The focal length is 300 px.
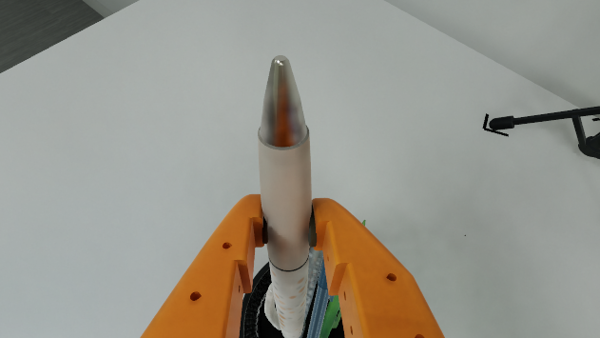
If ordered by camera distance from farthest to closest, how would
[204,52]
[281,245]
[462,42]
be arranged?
1. [462,42]
2. [204,52]
3. [281,245]

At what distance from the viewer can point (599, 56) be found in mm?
347

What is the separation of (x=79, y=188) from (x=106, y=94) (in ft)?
0.400

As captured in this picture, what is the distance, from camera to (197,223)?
295 millimetres

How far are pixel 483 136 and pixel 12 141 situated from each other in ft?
1.752

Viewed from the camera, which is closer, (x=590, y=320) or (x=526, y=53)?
(x=590, y=320)

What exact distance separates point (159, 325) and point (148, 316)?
260mm

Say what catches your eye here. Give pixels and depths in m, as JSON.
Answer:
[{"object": "light blue pen", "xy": [313, 328], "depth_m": 0.208}]

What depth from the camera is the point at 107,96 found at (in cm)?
35.8

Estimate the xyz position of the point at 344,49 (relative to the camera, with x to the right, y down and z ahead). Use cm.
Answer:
(6.3, -16.7, 41.9)

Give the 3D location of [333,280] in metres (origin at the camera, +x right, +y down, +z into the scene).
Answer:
(0.006, 0.022, 0.058)

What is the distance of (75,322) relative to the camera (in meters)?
0.252

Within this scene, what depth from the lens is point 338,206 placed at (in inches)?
2.58

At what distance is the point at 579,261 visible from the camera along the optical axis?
0.301m

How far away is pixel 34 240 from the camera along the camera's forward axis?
0.916ft

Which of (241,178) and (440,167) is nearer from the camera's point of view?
(241,178)

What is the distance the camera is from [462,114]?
0.378 m

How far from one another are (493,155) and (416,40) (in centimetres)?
19.9
